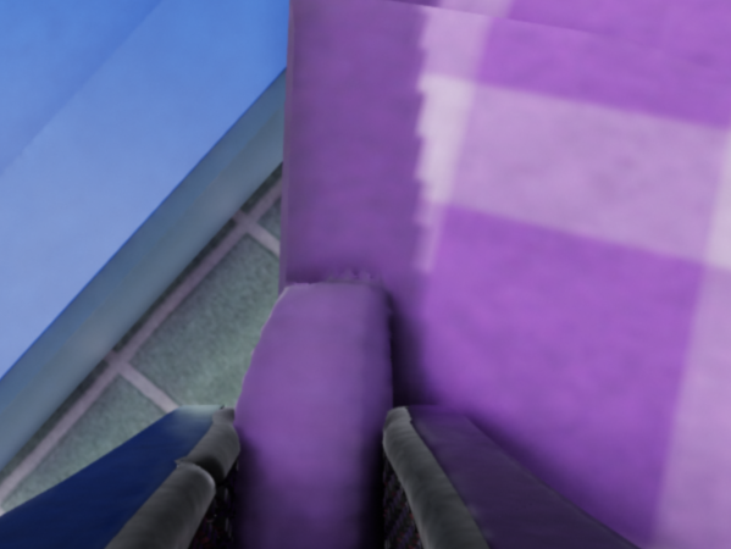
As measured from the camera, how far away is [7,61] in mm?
194

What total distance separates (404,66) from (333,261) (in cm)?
2.1

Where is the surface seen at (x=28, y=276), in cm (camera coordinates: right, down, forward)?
(-4.8, 0.0, 12.4)

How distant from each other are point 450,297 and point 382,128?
0.019 metres

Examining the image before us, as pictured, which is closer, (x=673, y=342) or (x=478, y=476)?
(x=478, y=476)

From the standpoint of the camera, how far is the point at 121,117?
127 mm

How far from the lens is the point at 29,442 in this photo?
0.181 m

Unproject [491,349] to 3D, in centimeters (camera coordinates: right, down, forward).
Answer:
(1.2, 0.7, 8.2)

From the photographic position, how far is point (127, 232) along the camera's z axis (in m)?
0.123

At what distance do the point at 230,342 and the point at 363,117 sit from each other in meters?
0.101

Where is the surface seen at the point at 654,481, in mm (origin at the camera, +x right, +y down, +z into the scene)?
(26, 19, 78)

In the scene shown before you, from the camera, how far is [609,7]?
90mm

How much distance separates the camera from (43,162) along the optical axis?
4.99 inches

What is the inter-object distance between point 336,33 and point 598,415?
0.046m

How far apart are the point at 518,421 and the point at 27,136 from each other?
148 mm

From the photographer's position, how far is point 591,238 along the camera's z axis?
0.083 metres

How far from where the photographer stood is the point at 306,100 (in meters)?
0.089

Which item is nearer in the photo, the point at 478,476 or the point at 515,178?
the point at 478,476

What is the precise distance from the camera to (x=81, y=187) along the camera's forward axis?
0.125 meters

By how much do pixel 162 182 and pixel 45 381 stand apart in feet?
0.211
